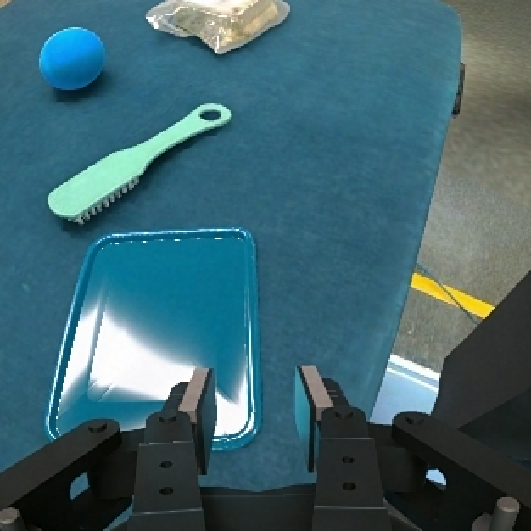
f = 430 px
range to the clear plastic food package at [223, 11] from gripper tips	39.4 cm
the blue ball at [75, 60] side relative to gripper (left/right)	left
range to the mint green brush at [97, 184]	27.9 cm
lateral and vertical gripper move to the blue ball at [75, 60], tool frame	left: 15.7 cm, then up: 21.0 cm
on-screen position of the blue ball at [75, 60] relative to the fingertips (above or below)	above
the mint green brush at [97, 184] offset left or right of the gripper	left: 10.8 cm
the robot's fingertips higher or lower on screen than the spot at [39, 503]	higher
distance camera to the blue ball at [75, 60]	31.8 cm
